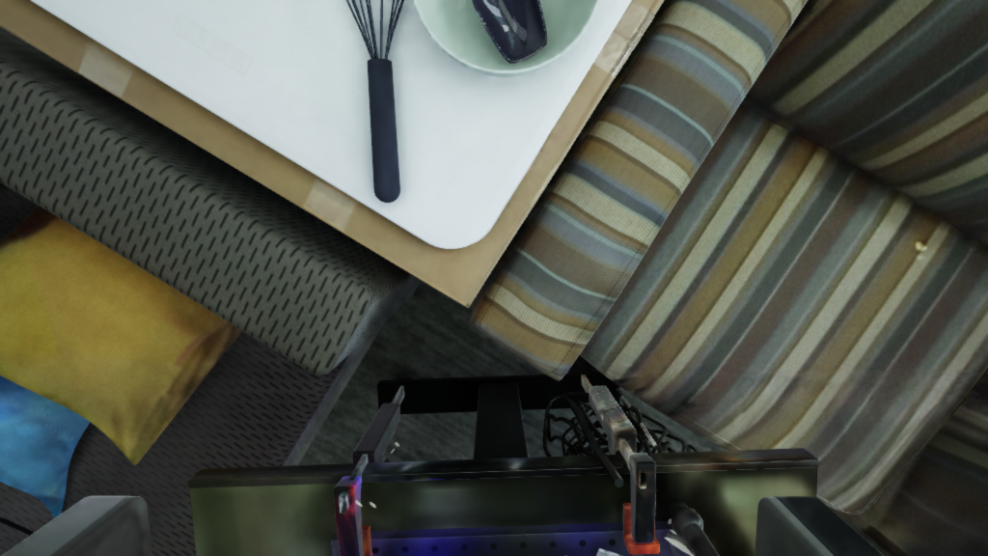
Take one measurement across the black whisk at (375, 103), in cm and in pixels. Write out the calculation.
True span ≈ 13.6 cm
Opposite edges: (375, 32), (375, 194)
Span in pixels = 194 - 32 = 162 px
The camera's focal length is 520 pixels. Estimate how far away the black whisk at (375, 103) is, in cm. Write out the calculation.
Depth = focal length * true span / span in pixels = 520 * 13.6 / 162 = 43.7 cm
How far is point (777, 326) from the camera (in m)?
0.74
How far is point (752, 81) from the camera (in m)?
0.54
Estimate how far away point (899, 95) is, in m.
0.58
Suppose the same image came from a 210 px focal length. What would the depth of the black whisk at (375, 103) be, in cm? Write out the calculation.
Depth = focal length * true span / span in pixels = 210 * 13.6 / 162 = 17.6 cm
